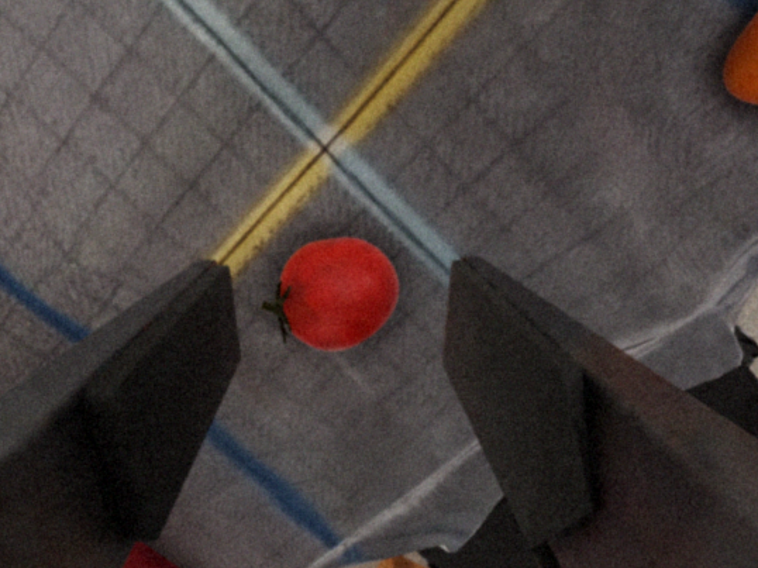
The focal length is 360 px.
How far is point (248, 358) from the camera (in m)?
0.12
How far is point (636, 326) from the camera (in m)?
0.11
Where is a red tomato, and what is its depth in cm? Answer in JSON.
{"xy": [352, 279], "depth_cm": 8.4}
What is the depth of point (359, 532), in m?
0.14
